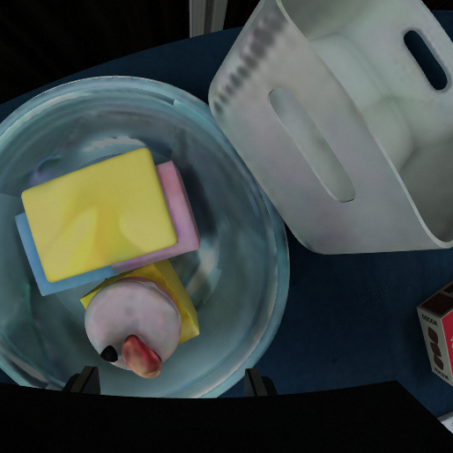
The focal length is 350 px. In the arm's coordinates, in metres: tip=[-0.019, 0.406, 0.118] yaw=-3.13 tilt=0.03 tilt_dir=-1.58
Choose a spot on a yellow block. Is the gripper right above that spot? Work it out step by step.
Yellow block: at (98, 209)
Where the gripper would land: (174, 350)
Offset right in the image ≈ -0.054 m
Offset up in the image ≈ 0.100 m
Image right, in the arm's axes = (cos(yaw), sin(yaw)) = (cos(-3.13), sin(-3.13)) = (-1.000, -0.012)
Image up, in the arm's axes = (-sin(yaw), cos(yaw)) = (0.012, -1.000)
Move = offset right * image right + offset up * image up = -0.054 * (-1.000, -0.012) + 0.100 * (0.012, -1.000) = (0.055, -0.099) m
Target = tip + move = (-0.019, 0.406) + (0.055, -0.099) = (0.036, 0.307) m
Length of the move = sqrt(0.055^2 + (-0.099)^2) = 0.113 m
Lined up (within 0.02 m)? 0.113 >= 0.02, so no
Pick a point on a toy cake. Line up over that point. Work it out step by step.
Toy cake: at (133, 321)
Where the gripper would land: (174, 350)
Offset right in the image ≈ -0.028 m
Offset up in the image ≈ 0.023 m
Image right, in the arm's axes = (cos(yaw), sin(yaw)) = (cos(-3.13), sin(-3.13)) = (-1.000, -0.012)
Image up, in the arm's axes = (-sin(yaw), cos(yaw)) = (0.012, -1.000)
Move = offset right * image right + offset up * image up = -0.028 * (-1.000, -0.012) + 0.023 * (0.012, -1.000) = (0.028, -0.023) m
Target = tip + move = (-0.019, 0.406) + (0.028, -0.023) = (0.009, 0.383) m
Length of the move = sqrt(0.028^2 + (-0.023)^2) = 0.036 m
Lined up before moving (within 0.02 m)? 0.036 >= 0.02, so no
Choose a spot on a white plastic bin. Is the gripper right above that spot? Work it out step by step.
White plastic bin: at (292, 105)
Where the gripper would land: (174, 350)
Offset right in the image ≈ 0.088 m
Offset up in the image ≈ 0.178 m
Image right, in the arm's axes = (cos(yaw), sin(yaw)) = (cos(-3.13), sin(-3.13)) = (-1.000, -0.012)
Image up, in the arm's axes = (-sin(yaw), cos(yaw)) = (0.012, -1.000)
Move = offset right * image right + offset up * image up = 0.088 * (-1.000, -0.012) + 0.178 * (0.012, -1.000) = (-0.086, -0.179) m
Target = tip + move = (-0.019, 0.406) + (-0.086, -0.179) = (-0.105, 0.227) m
Length of the move = sqrt((-0.086)^2 + (-0.179)^2) = 0.199 m
Lined up (within 0.02 m)? 0.199 >= 0.02, so no
